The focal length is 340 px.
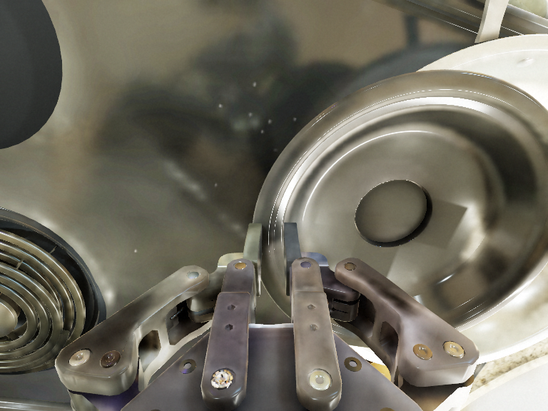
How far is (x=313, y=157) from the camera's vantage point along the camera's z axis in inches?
6.79

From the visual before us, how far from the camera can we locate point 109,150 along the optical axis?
0.292 metres

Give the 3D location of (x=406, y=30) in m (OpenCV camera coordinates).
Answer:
(0.107, -0.141, 0.270)

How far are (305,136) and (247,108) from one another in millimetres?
138

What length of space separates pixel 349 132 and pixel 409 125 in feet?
0.139

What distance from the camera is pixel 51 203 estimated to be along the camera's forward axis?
30.8 centimetres

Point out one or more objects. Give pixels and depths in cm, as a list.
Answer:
- burner [13, 286]: 31.1 cm

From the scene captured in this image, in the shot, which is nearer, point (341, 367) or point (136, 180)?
point (341, 367)

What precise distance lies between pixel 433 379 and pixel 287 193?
0.352 ft

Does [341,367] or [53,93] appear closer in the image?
[341,367]

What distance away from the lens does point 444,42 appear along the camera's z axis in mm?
276

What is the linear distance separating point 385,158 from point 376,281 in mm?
94

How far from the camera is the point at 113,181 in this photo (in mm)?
304

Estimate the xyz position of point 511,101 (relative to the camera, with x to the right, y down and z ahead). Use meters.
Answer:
(0.114, -0.050, 0.161)

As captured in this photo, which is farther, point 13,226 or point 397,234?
point 13,226

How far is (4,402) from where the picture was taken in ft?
1.336

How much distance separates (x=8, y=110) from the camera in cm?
30.5

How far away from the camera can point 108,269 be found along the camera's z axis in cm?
34.3
